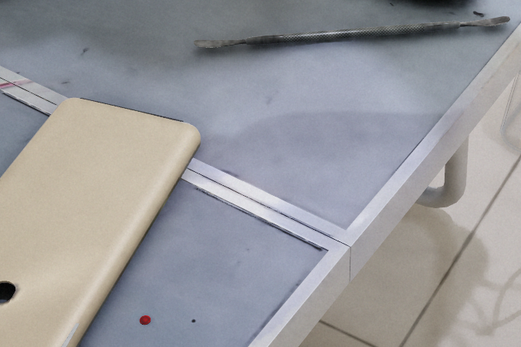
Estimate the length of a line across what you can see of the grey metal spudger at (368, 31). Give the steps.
Actual span ≈ 16.1 cm
Opposite edges: (195, 45), (509, 20)
Apparent span = √((509 - 195)² + (45 - 20)²) = 315 px
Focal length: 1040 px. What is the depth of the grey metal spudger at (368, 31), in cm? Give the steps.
Distance = focal length · actual span / apparent span = 1040 · 16.1 / 315 = 53.2 cm
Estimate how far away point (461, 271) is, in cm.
74.9
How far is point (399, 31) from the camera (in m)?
0.526
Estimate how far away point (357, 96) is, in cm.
49.2
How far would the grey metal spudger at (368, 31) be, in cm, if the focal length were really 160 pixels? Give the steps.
Distance = focal length · actual span / apparent span = 160 · 16.1 / 315 = 8.2 cm
